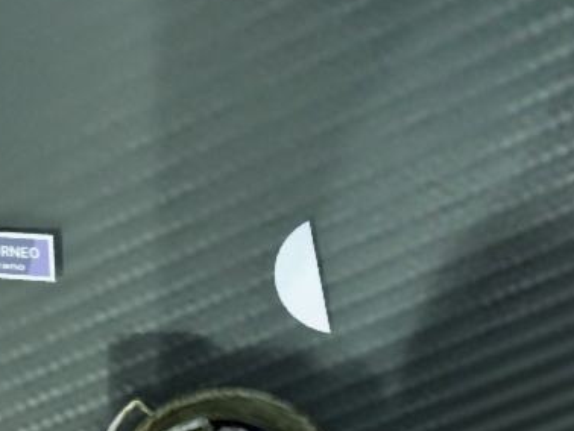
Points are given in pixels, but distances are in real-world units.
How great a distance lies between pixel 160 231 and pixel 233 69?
0.092 feet

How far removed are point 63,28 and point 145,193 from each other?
0.088 feet

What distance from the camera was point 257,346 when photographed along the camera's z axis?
119 millimetres

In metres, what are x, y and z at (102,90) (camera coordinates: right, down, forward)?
(-0.028, -0.019, 0.106)

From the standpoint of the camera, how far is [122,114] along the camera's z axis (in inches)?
4.22

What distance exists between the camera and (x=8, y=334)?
11.7 cm

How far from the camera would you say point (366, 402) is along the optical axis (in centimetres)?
12.3

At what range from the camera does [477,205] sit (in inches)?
4.45

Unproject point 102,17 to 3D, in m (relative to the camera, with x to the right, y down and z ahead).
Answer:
(-0.027, -0.029, 0.103)

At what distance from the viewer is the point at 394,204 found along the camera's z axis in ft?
0.369

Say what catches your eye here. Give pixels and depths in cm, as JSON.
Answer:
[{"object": "half circle scrap", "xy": [292, 257], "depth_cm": 11.2}]

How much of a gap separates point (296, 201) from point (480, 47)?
3.5 centimetres

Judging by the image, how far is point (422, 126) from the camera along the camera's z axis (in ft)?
0.358

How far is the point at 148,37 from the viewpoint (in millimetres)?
104

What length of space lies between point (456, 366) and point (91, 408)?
0.064 metres
